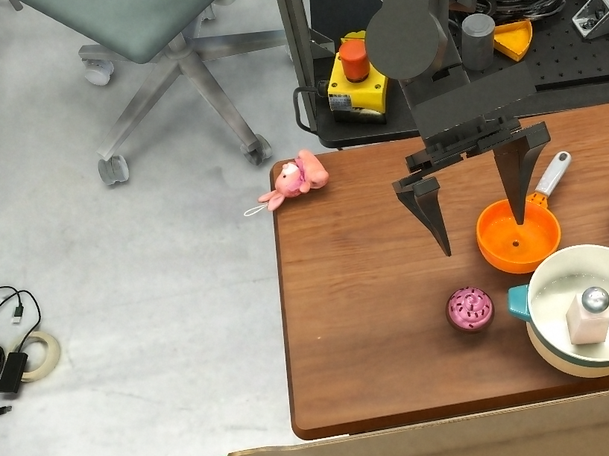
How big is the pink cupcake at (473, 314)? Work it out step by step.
True size ≈ 5.0 cm
Edge pixels: (452, 293), (487, 328)
Apparent size = √((487 − 452)² + (328 − 293)²) = 49 px
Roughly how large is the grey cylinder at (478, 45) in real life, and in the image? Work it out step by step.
True size ≈ 7.4 cm
Edge pixels: (478, 13), (478, 70)
Apparent size = 70 − 13 = 57 px
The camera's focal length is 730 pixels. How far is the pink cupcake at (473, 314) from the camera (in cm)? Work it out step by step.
Distance = focal length × true size / apparent size = 730 × 5.0 / 49 = 74.5 cm
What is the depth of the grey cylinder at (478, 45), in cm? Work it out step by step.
Distance = focal length × true size / apparent size = 730 × 7.4 / 57 = 94.8 cm
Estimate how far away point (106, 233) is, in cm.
178.8
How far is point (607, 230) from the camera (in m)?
0.815
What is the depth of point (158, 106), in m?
1.977
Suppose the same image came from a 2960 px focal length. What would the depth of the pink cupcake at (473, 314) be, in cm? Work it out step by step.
Distance = focal length × true size / apparent size = 2960 × 5.0 / 49 = 302.0 cm
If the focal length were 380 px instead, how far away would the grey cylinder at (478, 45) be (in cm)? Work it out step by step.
Distance = focal length × true size / apparent size = 380 × 7.4 / 57 = 49.3 cm
